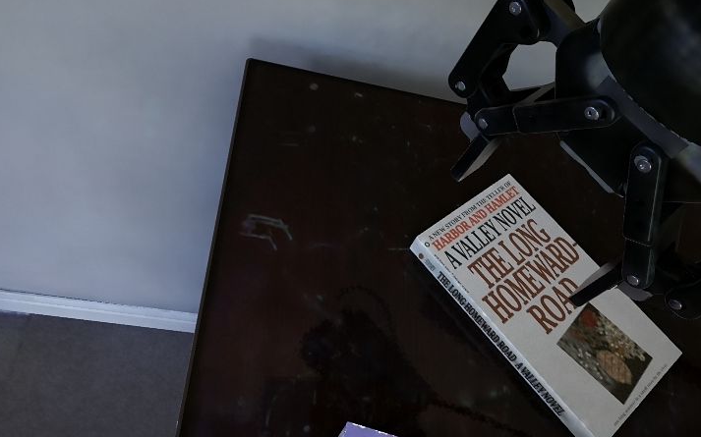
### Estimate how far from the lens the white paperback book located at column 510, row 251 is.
43.9 cm

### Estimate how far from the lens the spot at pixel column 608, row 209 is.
50.7 cm

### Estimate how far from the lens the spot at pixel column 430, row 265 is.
43.0 cm

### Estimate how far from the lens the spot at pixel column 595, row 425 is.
38.7 cm

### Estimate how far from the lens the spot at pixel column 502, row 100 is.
27.4 cm

